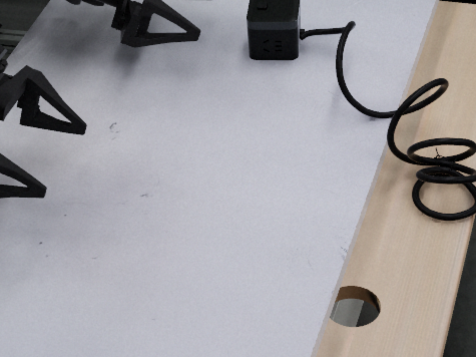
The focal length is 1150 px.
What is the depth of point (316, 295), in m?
1.088
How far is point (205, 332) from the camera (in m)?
1.067
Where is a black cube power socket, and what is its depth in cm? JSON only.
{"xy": [282, 26], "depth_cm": 135.6}
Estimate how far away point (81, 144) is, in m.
1.310
